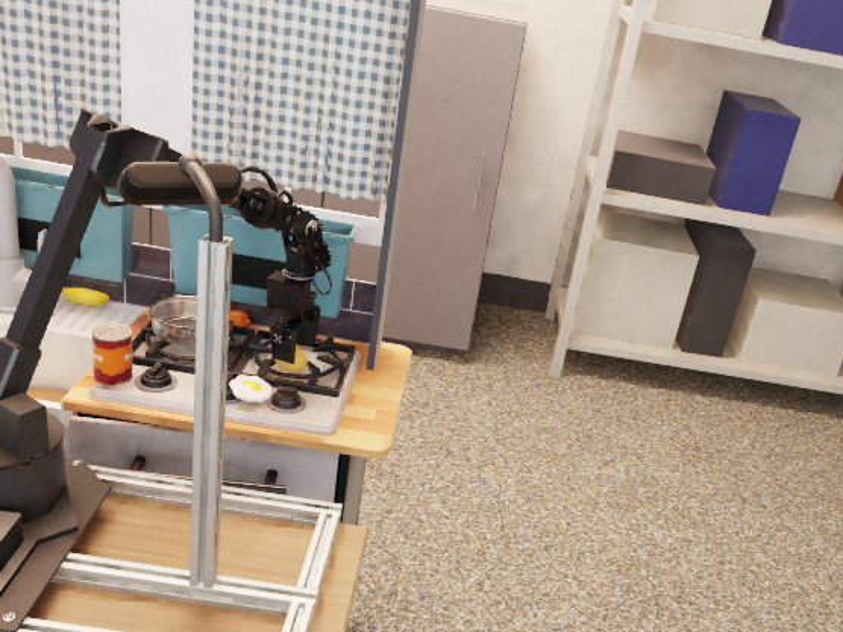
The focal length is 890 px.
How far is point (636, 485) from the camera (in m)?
2.07
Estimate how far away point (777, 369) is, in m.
2.54
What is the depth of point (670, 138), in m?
2.65
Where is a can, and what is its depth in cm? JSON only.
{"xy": [119, 337], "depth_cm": 104.9}
